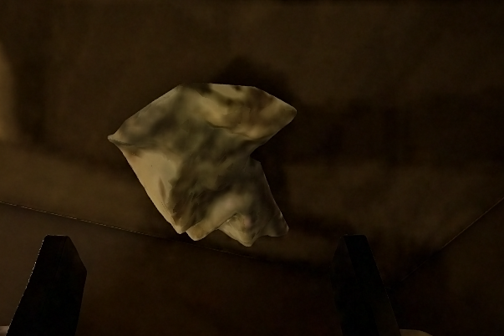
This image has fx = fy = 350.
(1) Check the distance from my fingertips to point (248, 174).
Solution: 34 millimetres from the fingertips.
(2) Distance-wise, which is closer to the fingertips: the crumpled tissue or point (277, 191)?
Solution: the crumpled tissue
